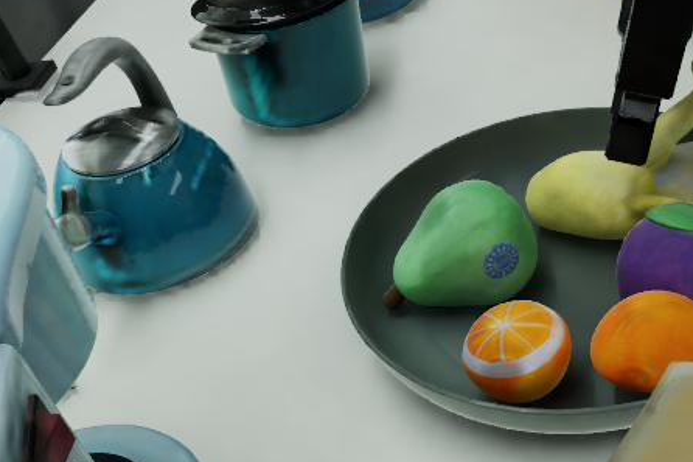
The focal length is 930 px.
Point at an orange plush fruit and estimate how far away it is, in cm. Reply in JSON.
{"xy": [628, 361], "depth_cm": 40.5}
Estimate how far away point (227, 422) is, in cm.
48.2
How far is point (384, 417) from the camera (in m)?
0.47
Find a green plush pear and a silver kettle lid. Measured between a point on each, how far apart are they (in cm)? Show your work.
Green plush pear: pixel (462, 251), depth: about 47.0 cm
Silver kettle lid: pixel (120, 142), depth: about 54.5 cm
Gap across the image: about 21.3 cm
Depth gap = 54.5 - 47.0 = 7.5 cm
Straight-line distance = sqrt(gap across the image^2 + depth gap^2) = sqrt(21.3^2 + 7.5^2) = 22.6 cm
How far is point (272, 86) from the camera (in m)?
0.65
